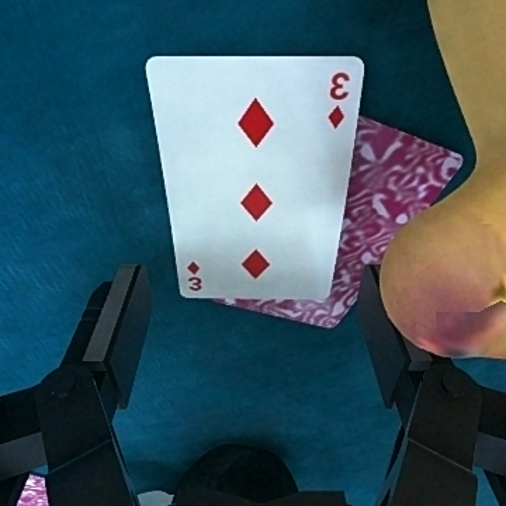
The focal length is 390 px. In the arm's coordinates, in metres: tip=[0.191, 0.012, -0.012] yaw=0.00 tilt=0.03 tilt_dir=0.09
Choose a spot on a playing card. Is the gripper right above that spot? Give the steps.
Playing card: pixel (293, 122)
Going straight down, the gripper lands at: (253, 259)
Error right in the picture: about 0.011 m
Error up in the picture: about 0.050 m
Picture right, in the arm's axes = (cos(yaw), sin(yaw)) = (cos(0.00), sin(0.00)) = (1.000, 0.000)
Picture up, in the arm's axes = (-sin(yaw), cos(yaw)) = (0.000, 1.000)
Move = error right * picture right + error up * picture up = 0.011 * (1.000, 0.000) + 0.050 * (0.000, 1.000) = (0.011, 0.050) m
New position = tip + move = (0.191, 0.012) + (0.011, 0.050) = (0.202, 0.062) m
Distance to move = sqrt(0.011^2 + 0.050^2) = 0.051 m
Lined up (within 0.02 m)? 0.051 >= 0.02, so no
